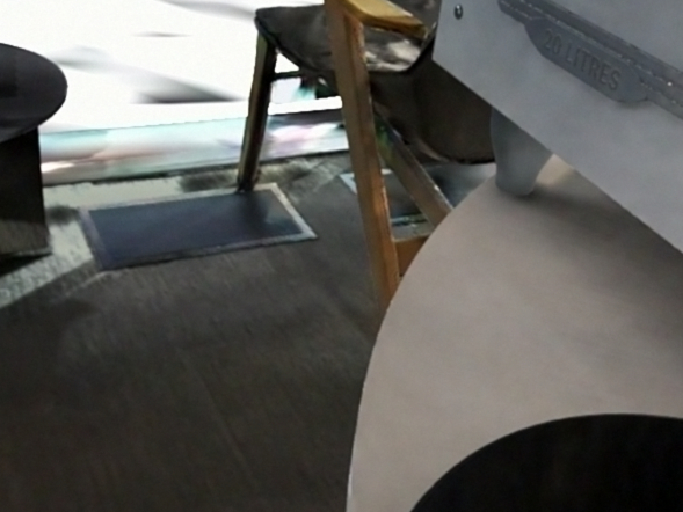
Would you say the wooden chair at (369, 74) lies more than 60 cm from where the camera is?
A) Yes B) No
A
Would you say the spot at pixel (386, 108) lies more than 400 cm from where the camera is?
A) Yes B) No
B
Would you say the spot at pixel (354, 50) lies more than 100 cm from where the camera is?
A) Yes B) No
A
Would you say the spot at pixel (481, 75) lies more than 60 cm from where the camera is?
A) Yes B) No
B
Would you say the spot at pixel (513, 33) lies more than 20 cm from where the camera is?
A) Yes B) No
A
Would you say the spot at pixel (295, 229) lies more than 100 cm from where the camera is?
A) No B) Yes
B
